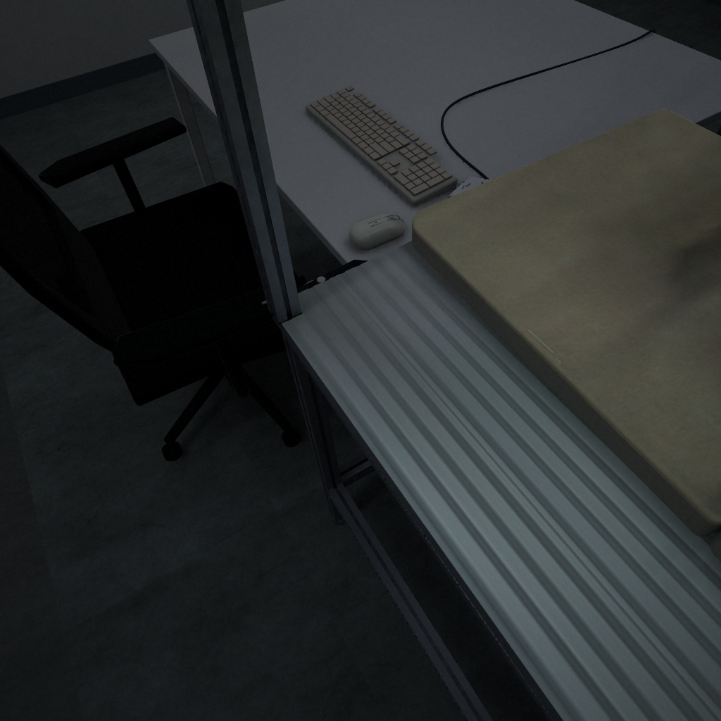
dist the spot at (581, 230) to the keyboard at (421, 172): 41.8 cm
the spot at (147, 209) vs the spot at (386, 296) depth delta: 80.0 cm
the keyboard at (421, 172) range from camera: 115.8 cm
depth reading for the mouse at (378, 229): 104.5 cm
the spot at (409, 132) depth from viewpoint: 124.6 cm
the spot at (581, 230) depth from viewpoint: 86.1 cm
farther from lens, the spot at (435, 213) or the spot at (153, 671): the spot at (153, 671)
the spot at (656, 622) distance from viewpoint: 55.7 cm
